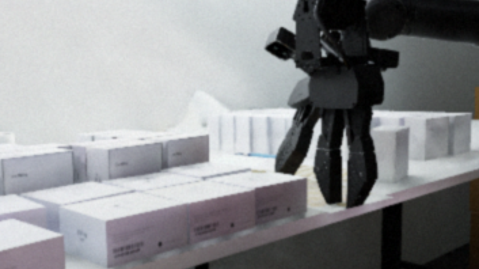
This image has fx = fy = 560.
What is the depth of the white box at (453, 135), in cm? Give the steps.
Actual size ~ 9.2 cm
Edge pixels: (453, 112), (453, 154)
Size in the image = 154 - 112 = 42 px
Distance = focal length * actual size / size in the image = 560 * 9.2 / 42 = 122.7 cm
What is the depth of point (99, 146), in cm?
77.3
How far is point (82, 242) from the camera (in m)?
0.559
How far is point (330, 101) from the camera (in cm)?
72.6
